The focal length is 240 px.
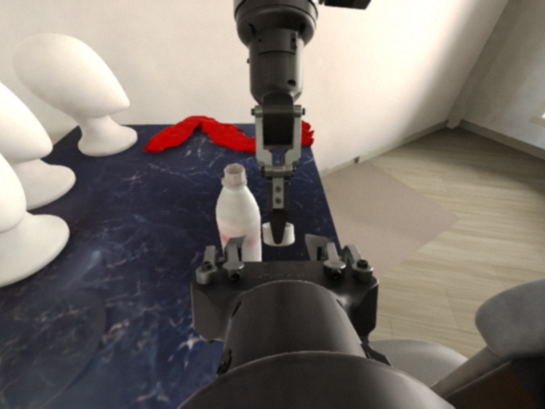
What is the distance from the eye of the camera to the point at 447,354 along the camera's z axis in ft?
2.495

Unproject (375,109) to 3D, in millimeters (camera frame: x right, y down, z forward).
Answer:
(737, -679, 1717)

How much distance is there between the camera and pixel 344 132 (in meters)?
1.683

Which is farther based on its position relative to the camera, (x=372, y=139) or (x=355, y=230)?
(x=372, y=139)

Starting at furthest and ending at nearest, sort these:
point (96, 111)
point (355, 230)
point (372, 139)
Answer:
point (372, 139)
point (355, 230)
point (96, 111)

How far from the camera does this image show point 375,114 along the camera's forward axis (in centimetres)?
175.3

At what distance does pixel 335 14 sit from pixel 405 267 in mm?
1301

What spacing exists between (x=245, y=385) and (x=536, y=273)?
1873 millimetres

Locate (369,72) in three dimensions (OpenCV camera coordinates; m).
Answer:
(0.591, -0.806, 1.461)

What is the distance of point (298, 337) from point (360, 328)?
62 millimetres

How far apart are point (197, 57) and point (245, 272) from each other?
102.7 cm

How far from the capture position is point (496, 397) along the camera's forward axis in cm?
28.3

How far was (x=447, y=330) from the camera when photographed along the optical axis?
105.2cm

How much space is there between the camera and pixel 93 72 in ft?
1.931

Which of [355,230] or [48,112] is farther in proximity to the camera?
[355,230]

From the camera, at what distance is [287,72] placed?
0.199 meters

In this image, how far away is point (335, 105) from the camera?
147.7 cm

